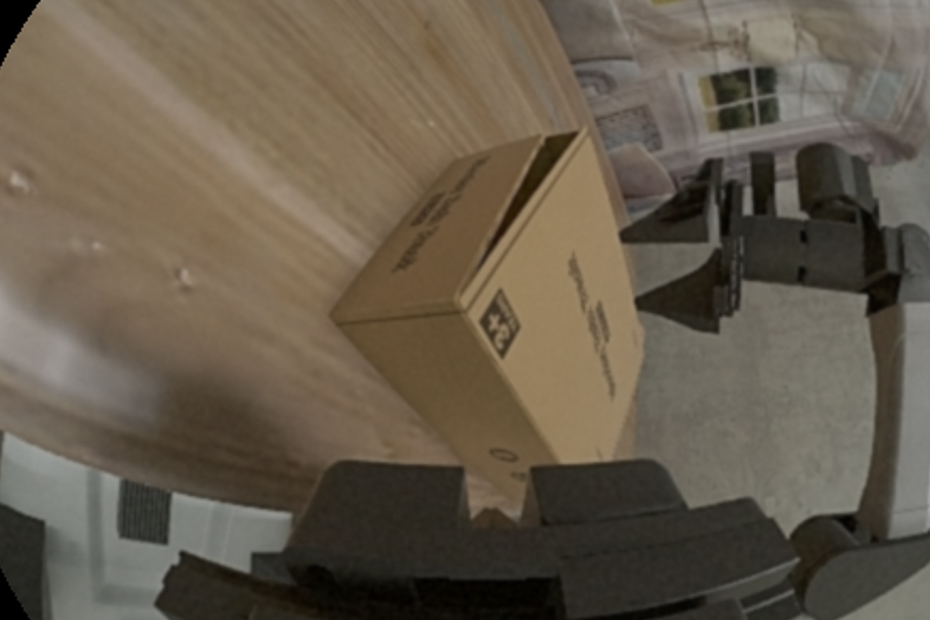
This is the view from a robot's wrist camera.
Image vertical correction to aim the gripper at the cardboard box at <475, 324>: Up
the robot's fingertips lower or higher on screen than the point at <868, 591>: Higher
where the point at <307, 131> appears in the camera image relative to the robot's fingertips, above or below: Above
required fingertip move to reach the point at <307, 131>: 7.7 cm left / 15.5 cm up / 5.0 cm forward
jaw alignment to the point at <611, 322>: 7.6 cm right / 4.4 cm up
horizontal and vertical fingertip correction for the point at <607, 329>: 7.2 cm right / 4.3 cm up
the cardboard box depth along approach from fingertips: 0.5 cm
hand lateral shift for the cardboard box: 0.4 cm left
